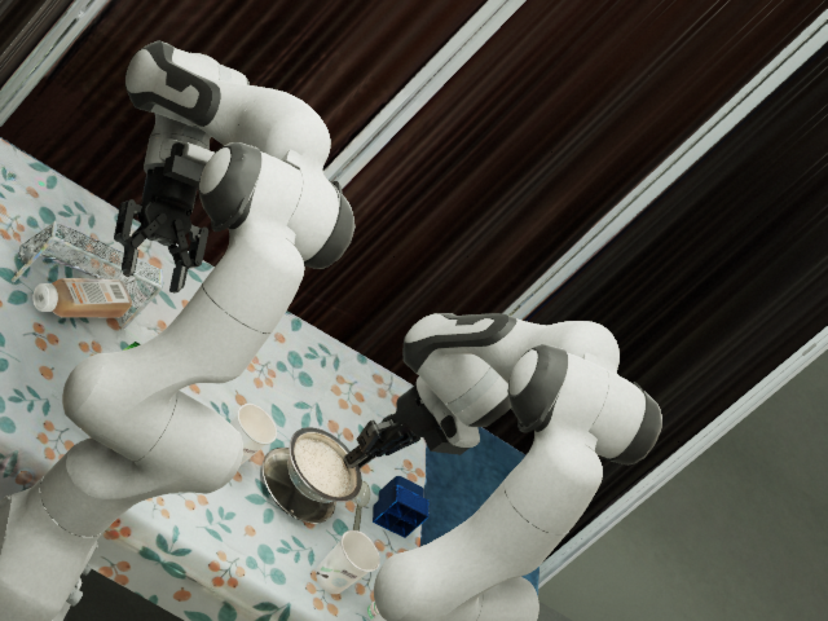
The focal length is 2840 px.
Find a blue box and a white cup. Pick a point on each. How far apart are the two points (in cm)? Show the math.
Blue box: pixel (408, 500), depth ≈ 441.4 cm
White cup: pixel (356, 551), depth ≈ 428.5 cm
Difference across the image ≈ 10.4 cm
Depth difference = 441.4 - 428.5 = 12.9 cm
Straight-line distance = √(difference across the image² + depth difference²) = √(10.4² + 12.9²) = 16.6 cm
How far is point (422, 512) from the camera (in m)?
4.417
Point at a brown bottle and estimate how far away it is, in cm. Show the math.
Pixel: (109, 291)
Opposite edges: (91, 316), (92, 279)
Apparent size = √((92 - 91)² + (316 - 279)²) = 37 px
Real size ≈ 5.6 cm
Distance = focal length · real size / apparent size = 2840 · 5.6 / 37 = 429.8 cm
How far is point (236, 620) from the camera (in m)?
4.220
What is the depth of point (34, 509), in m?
3.782
